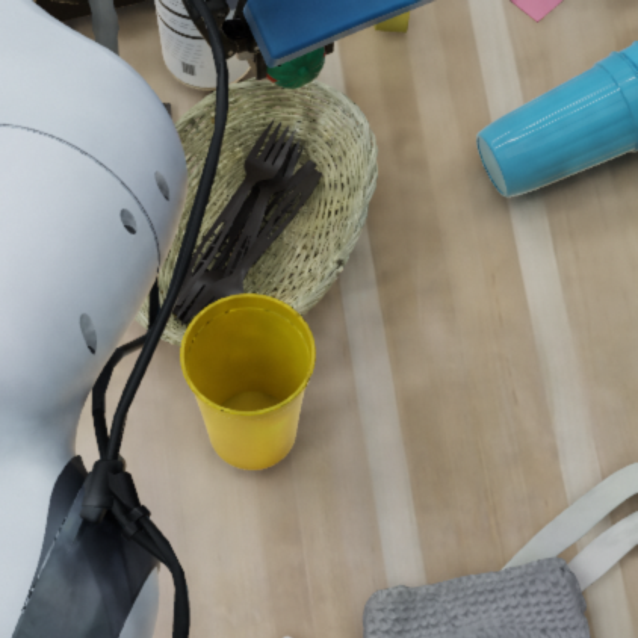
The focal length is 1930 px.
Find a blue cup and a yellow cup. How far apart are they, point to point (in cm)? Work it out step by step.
Blue cup: at (603, 103), depth: about 137.3 cm
Yellow cup: at (256, 383), depth: about 134.4 cm
Gap in the image plane: about 31.8 cm
Depth gap = 137.3 - 134.4 = 2.9 cm
Straight-line distance = sqrt(gap in the image plane^2 + depth gap^2) = sqrt(31.8^2 + 2.9^2) = 31.9 cm
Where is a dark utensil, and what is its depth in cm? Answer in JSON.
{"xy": [259, 215], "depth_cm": 138.9}
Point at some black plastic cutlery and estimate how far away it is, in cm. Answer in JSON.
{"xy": [268, 170], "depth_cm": 141.0}
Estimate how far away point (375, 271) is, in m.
1.40
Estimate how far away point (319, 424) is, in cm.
134.7
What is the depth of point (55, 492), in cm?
76.4
